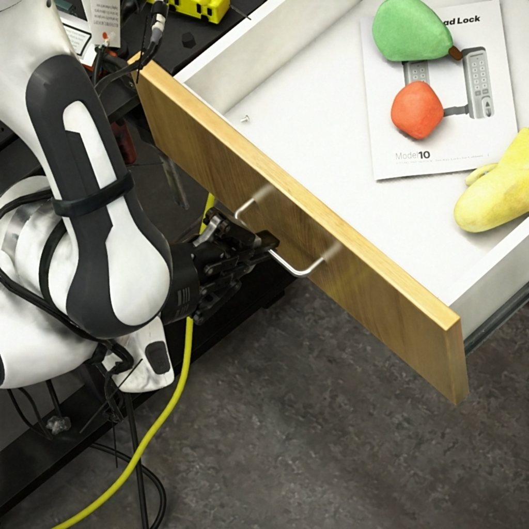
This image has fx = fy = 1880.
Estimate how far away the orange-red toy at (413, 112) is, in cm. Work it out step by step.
Physical span ≈ 5.2 cm
Opposite edges: (399, 128), (433, 90)
Apparent span = √((433 − 399)² + (128 − 90)²) = 51 px
Distance from the camera = focal length × physical span / apparent span = 1880 × 5.2 / 51 = 191.7 cm
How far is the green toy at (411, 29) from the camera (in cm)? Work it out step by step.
Physical span ≈ 8.0 cm
Opposite edges: (372, 31), (448, 29)
Apparent span = √((448 − 372)² + (31 − 29)²) = 76 px
Distance from the camera = focal length × physical span / apparent span = 1880 × 8.0 / 76 = 197.9 cm
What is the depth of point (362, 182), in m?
1.921
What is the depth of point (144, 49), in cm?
201.9
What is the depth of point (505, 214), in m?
1.828
